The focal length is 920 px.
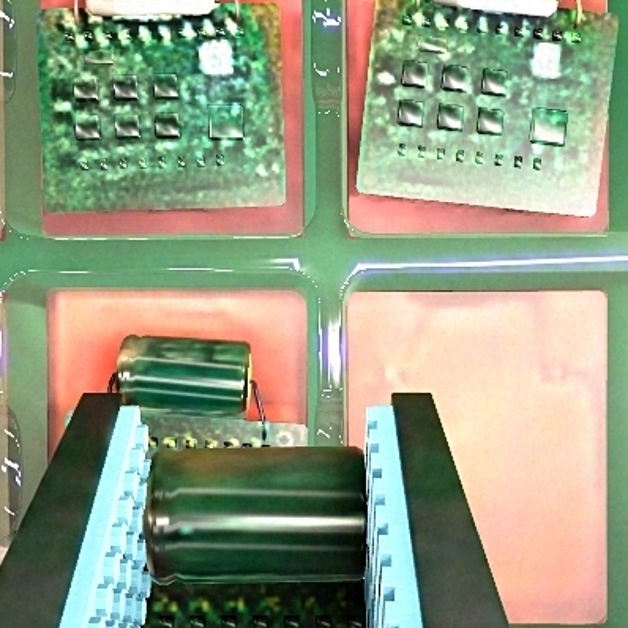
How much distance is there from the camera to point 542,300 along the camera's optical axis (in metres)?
0.205

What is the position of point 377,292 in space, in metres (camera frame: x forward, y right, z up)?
(0.205, 0.014, 0.005)

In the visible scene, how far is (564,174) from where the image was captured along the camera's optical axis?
20.0 centimetres

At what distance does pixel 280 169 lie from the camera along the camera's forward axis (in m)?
0.199

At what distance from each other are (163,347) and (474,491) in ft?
0.247

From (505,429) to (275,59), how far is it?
95 millimetres

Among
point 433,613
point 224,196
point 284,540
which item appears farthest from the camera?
point 224,196

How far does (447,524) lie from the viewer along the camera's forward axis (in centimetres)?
9.0

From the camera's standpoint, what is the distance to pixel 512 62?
0.654ft

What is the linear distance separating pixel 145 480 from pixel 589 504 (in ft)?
0.416

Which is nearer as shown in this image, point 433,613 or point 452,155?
point 433,613

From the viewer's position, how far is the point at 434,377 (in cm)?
20.4

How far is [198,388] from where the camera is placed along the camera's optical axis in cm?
18.6

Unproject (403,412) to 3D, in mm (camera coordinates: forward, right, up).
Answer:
(106, 10, -11)

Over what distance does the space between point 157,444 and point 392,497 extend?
0.355ft

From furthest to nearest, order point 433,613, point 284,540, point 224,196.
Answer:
1. point 224,196
2. point 284,540
3. point 433,613

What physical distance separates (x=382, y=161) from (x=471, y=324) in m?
0.040

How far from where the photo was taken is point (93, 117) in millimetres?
198

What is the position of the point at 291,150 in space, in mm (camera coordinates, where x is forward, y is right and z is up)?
(205, -5, 36)

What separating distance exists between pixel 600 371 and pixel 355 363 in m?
0.054

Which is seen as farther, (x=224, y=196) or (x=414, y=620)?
(x=224, y=196)

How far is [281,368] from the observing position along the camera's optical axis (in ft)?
0.668

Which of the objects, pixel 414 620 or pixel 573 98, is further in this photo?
pixel 573 98
